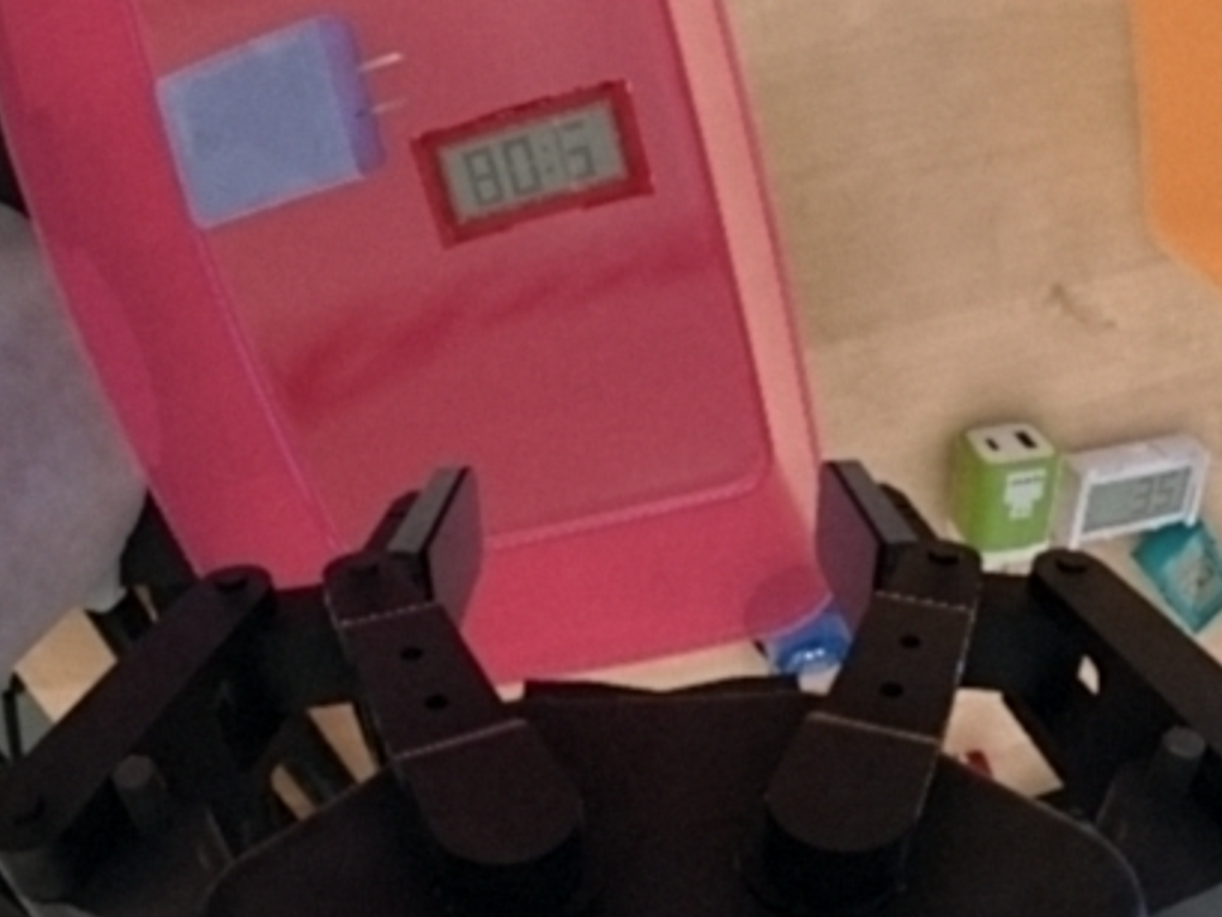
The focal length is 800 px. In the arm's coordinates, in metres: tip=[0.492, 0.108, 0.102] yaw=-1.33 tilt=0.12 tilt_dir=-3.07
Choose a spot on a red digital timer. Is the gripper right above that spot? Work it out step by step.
Red digital timer: pixel (605, 162)
Going straight down, the gripper lands at: (647, 326)
Error right in the image ≈ -0.012 m
Error up in the image ≈ 0.053 m
Image right, in the arm's axes = (cos(yaw), sin(yaw)) = (cos(-1.33), sin(-1.33)) = (0.238, -0.971)
Image up, in the arm's axes = (-sin(yaw), cos(yaw)) = (0.971, 0.238)
Move = error right × image right + error up × image up = -0.012 × (0.238, -0.971) + 0.053 × (0.971, 0.238) = (0.049, 0.024) m
Goal = tip + move = (0.492, 0.108) + (0.049, 0.024) = (0.541, 0.132) m
Length of the move = √(0.049² + 0.024²) = 0.055 m
Lined up (within 0.02 m)? 0.055 ≥ 0.02, so no
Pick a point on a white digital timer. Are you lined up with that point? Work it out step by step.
White digital timer: pixel (1100, 494)
Going straight down, the gripper lands at: (647, 326)
Error right in the image ≈ 0.170 m
Error up in the image ≈ -0.062 m
Image right, in the arm's axes = (cos(yaw), sin(yaw)) = (cos(-1.33), sin(-1.33)) = (0.238, -0.971)
Image up, in the arm's axes = (-sin(yaw), cos(yaw)) = (0.971, 0.238)
Move = error right × image right + error up × image up = 0.170 × (0.238, -0.971) + (-0.062) × (0.971, 0.238) = (-0.020, -0.180) m
Goal = tip + move = (0.492, 0.108) + (-0.020, -0.180) = (0.472, -0.072) m
Length of the move = √((-0.020)² + (-0.180)²) = 0.181 m
Lined up (within 0.02 m)? 0.181 ≥ 0.02, so no
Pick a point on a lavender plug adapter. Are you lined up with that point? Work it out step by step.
Lavender plug adapter: pixel (243, 123)
Going straight down, the gripper lands at: (647, 326)
Error right in the image ≈ -0.111 m
Error up in the image ≈ 0.073 m
Image right, in the arm's axes = (cos(yaw), sin(yaw)) = (cos(-1.33), sin(-1.33)) = (0.238, -0.971)
Image up, in the arm's axes = (-sin(yaw), cos(yaw)) = (0.971, 0.238)
Move = error right × image right + error up × image up = -0.111 × (0.238, -0.971) + 0.073 × (0.971, 0.238) = (0.044, 0.125) m
Goal = tip + move = (0.492, 0.108) + (0.044, 0.125) = (0.536, 0.233) m
Length of the move = √(0.044² + 0.125²) = 0.133 m
Lined up (within 0.02 m)? 0.133 ≥ 0.02, so no
